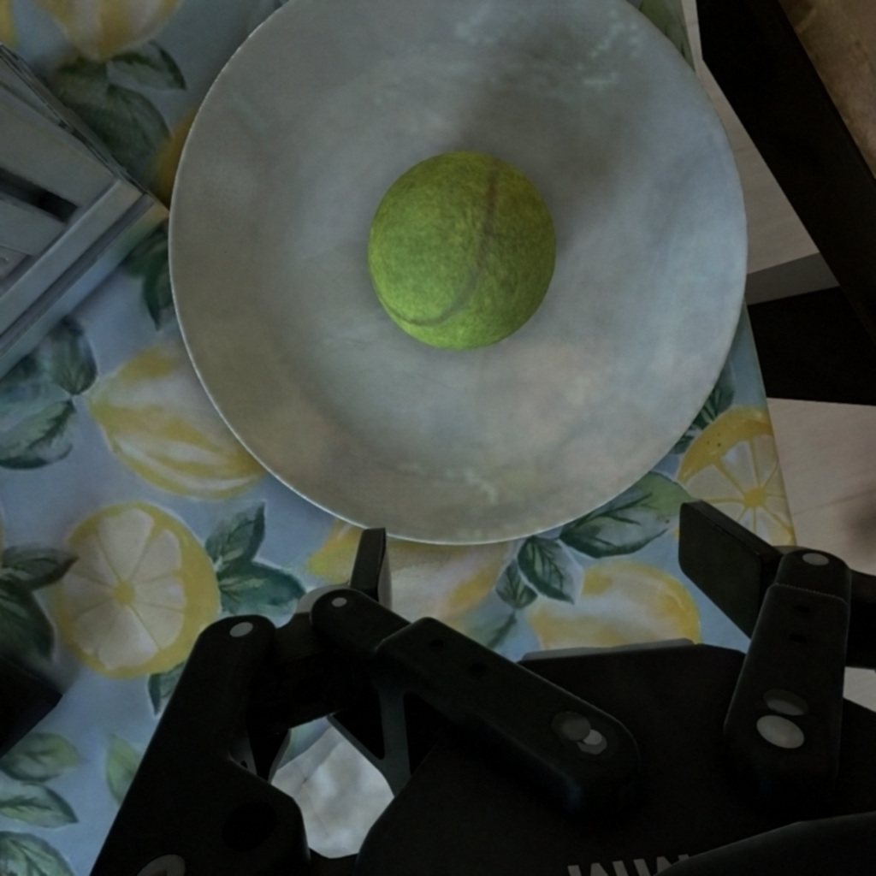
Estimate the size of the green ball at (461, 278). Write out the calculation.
Real span ≈ 6.2 cm
Endpoints: (461, 151), (461, 349)
Span in the image = 349 − 151 = 198 px
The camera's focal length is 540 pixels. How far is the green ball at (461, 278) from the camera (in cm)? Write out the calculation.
Distance from the camera = focal length × real span ÷ span in the image = 540 × 6.2 ÷ 198 = 16.9 cm
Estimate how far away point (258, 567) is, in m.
0.24
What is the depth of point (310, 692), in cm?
10.5
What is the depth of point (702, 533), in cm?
14.4
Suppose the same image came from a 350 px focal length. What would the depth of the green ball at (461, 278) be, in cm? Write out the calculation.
Distance from the camera = focal length × real span ÷ span in the image = 350 × 6.2 ÷ 198 = 11.0 cm
